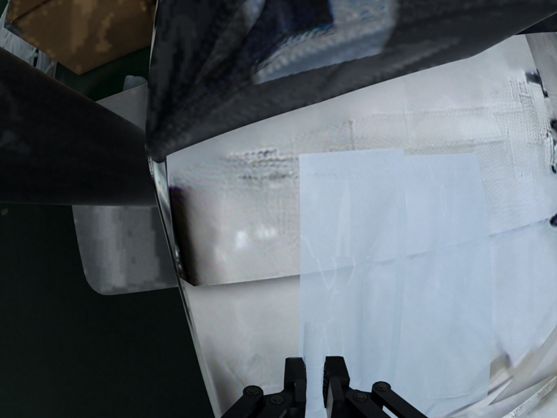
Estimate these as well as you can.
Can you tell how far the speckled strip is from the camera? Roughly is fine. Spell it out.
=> Seventeen centimetres
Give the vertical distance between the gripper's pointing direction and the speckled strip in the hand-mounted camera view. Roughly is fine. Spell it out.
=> Down by twelve centimetres
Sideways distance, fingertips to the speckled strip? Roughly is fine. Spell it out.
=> Right by twenty-one centimetres
